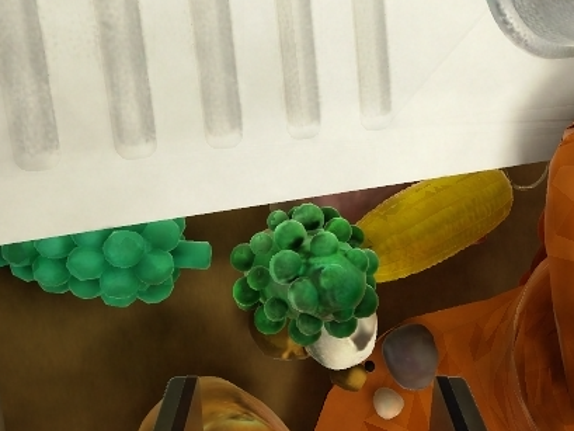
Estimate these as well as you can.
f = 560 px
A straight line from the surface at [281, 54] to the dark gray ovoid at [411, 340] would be 0.122 m long.
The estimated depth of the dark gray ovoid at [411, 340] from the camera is 0.201 m.
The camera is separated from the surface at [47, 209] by 0.109 m.
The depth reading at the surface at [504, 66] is 0.140 m.
